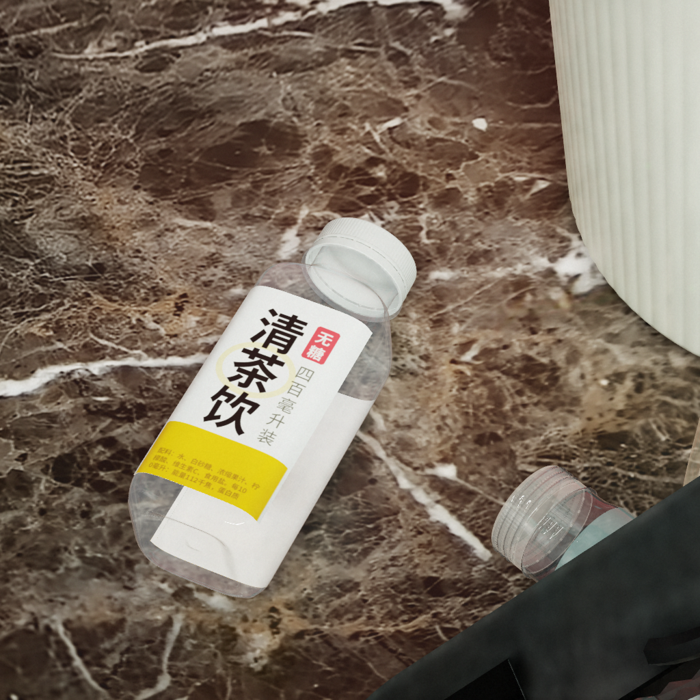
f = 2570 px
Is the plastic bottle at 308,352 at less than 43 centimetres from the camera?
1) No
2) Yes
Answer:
1)
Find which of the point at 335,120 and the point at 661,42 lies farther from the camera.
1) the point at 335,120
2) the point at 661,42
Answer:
1)
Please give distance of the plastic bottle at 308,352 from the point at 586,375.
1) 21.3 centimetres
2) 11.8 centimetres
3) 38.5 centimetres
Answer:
2)
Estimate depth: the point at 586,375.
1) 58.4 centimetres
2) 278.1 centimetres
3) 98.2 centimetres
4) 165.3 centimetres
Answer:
3)
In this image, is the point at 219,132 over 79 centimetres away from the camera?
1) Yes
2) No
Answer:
1)
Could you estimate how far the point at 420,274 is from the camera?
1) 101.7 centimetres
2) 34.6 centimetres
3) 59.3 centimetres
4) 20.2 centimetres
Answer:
1)
